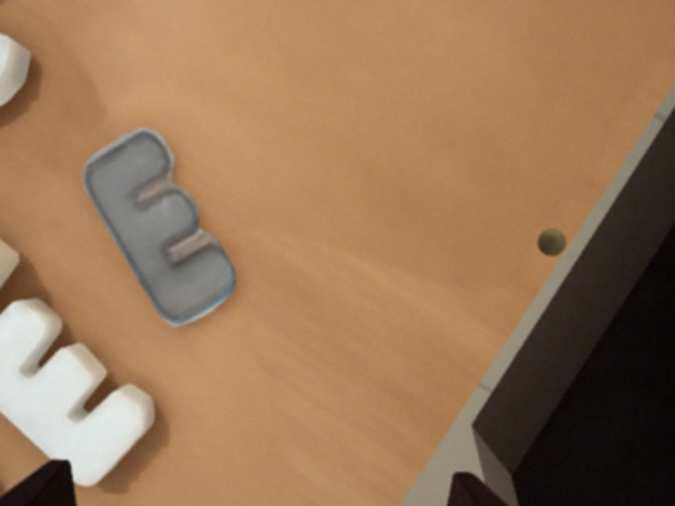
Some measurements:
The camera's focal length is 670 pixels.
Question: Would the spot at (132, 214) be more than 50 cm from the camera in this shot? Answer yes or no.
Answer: no

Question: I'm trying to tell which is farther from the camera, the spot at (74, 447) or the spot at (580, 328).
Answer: spot at (580, 328)

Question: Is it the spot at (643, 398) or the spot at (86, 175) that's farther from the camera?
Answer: spot at (643, 398)

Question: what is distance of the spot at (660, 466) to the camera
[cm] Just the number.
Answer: 64.9

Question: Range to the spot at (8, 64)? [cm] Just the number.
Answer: 22.1

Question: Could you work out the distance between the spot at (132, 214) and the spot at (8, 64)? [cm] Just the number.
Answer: 6.5

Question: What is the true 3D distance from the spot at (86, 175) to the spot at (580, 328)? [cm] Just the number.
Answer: 60.0

